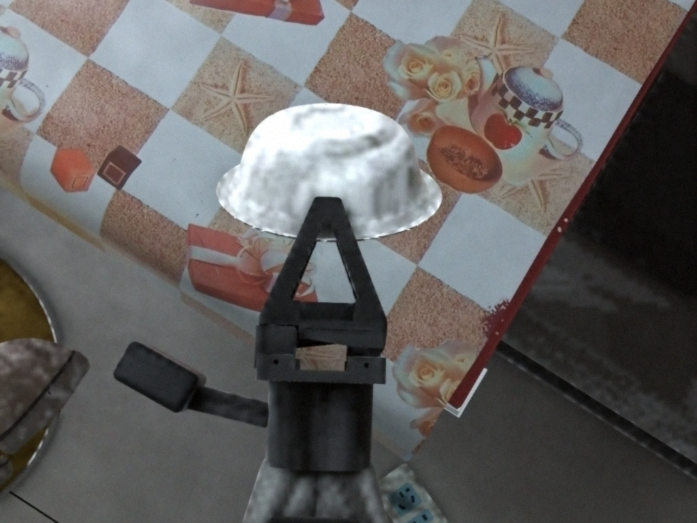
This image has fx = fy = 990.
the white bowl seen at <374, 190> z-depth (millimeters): 553
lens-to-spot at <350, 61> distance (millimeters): 693
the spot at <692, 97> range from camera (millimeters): 1060
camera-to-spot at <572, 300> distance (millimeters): 1040
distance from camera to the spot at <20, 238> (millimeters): 1224
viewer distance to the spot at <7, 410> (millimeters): 901
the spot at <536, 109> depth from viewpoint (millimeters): 690
